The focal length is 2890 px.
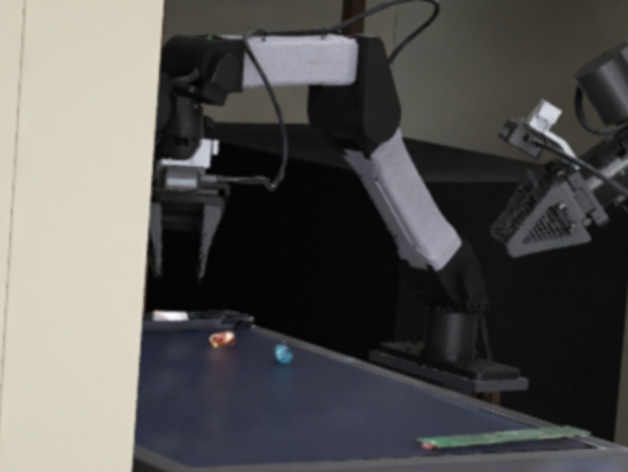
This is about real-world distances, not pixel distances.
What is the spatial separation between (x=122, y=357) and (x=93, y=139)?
0.560 ft

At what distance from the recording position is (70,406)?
2.183m

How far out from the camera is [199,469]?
92.68 inches

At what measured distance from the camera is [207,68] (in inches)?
122.13

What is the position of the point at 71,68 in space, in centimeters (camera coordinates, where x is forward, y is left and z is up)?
(214.1, 17.9, 12.4)

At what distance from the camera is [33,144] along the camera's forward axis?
2131mm

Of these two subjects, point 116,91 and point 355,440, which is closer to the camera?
point 116,91

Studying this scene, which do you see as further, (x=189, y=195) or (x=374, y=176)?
(x=374, y=176)

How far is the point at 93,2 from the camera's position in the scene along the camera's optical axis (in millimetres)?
2143

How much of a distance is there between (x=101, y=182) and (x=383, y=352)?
1411mm

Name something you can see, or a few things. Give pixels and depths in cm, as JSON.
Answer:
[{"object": "long dark gray tray", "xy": [202, 321], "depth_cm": 304.7}]

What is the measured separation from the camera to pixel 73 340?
2.176 m

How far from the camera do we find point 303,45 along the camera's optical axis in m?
3.217

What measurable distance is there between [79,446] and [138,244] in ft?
0.524

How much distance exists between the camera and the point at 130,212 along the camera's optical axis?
2.188 meters

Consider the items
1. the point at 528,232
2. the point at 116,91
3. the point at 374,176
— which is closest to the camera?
the point at 116,91

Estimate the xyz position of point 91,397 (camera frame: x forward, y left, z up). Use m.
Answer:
(2.193, 0.168, -0.122)

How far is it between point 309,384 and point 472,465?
0.344 meters
